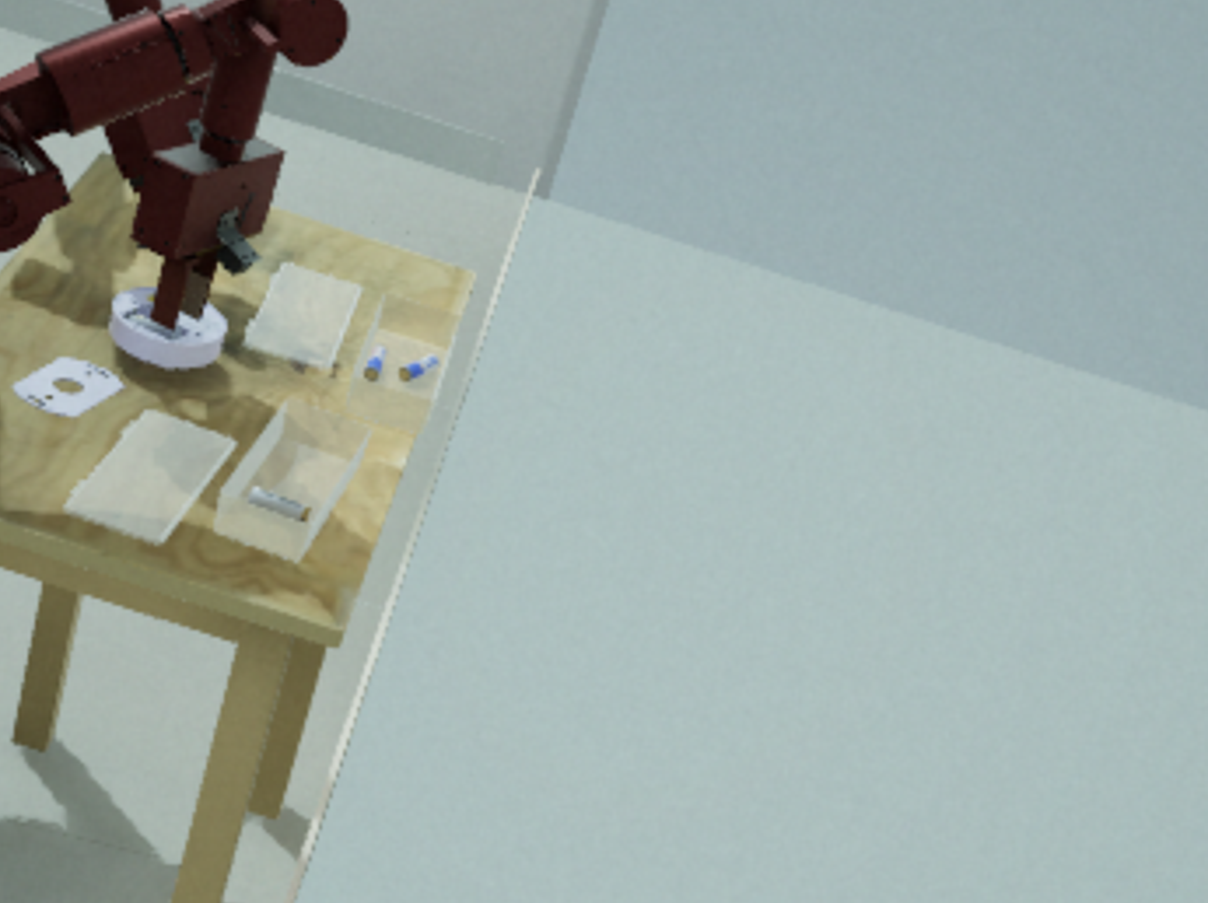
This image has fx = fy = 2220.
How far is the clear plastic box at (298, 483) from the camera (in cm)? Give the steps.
Physical size ≈ 8.7 cm
Edge pixels: (248, 452), (335, 506)
Size in the image = √((335 - 248)² + (506 - 452)²) = 102 px
Distance = focal length × physical size / size in the image = 2220 × 8.7 / 102 = 189.4 cm
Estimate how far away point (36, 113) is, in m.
1.664
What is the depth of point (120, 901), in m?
2.380
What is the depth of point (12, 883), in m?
2.352
